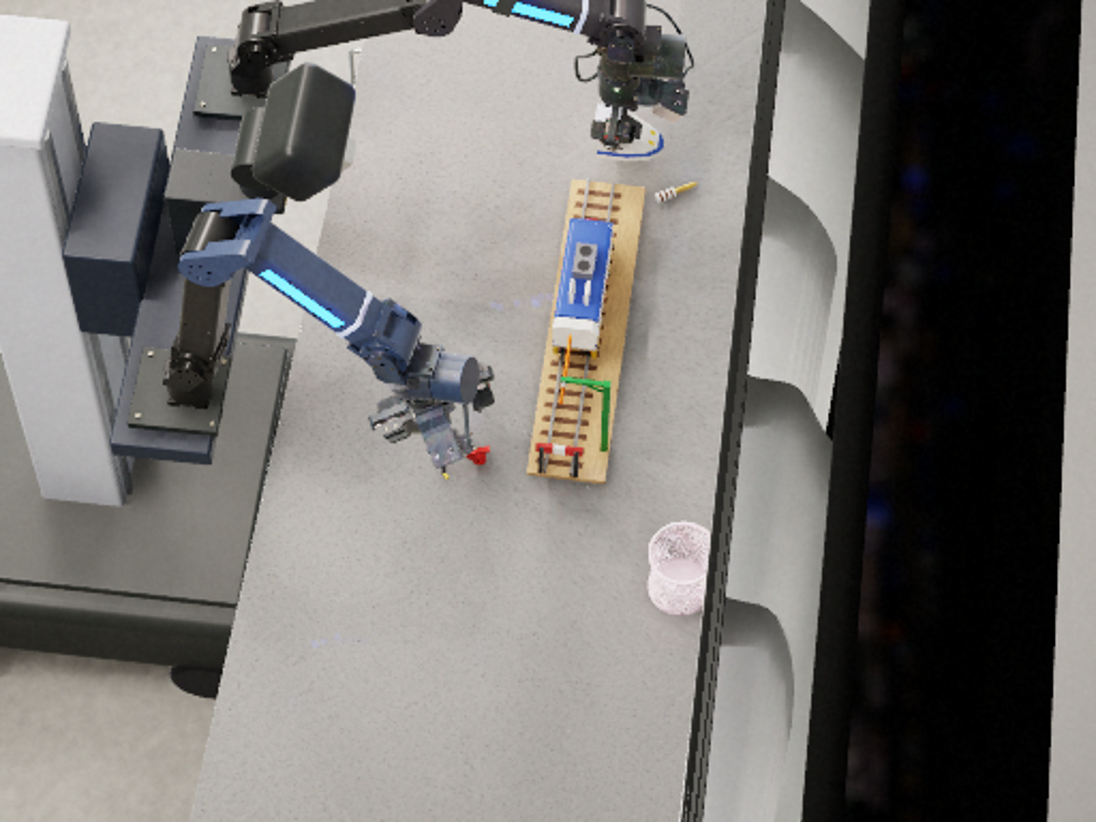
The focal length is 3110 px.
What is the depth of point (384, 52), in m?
4.548
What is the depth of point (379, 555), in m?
4.140
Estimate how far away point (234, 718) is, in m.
4.022
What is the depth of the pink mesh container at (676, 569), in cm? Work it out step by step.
Actual span: about 12.5 cm
Edge pixels: (672, 614), (681, 522)
Apparent span = sqrt((681 - 672)^2 + (614 - 522)^2) = 92 px
Distance from the camera = focal length * actual span / apparent span = 3110 * 12.5 / 92 = 422.6 cm
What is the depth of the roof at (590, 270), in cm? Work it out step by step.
Actual span: about 5.9 cm
Edge pixels: (563, 267), (605, 273)
Apparent span = sqrt((605 - 563)^2 + (273 - 267)^2) = 42 px
Distance from the camera = focal length * actual span / apparent span = 3110 * 5.9 / 42 = 436.9 cm
